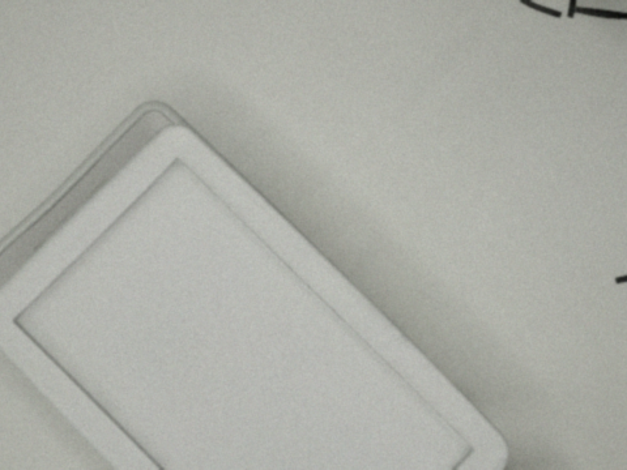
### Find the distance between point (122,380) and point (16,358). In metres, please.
0.073m

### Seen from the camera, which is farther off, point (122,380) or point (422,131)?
point (422,131)

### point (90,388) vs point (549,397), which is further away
point (549,397)

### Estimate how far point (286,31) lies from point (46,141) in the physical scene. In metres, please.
0.217m

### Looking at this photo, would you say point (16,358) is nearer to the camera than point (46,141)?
yes

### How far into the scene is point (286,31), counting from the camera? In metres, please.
0.880m

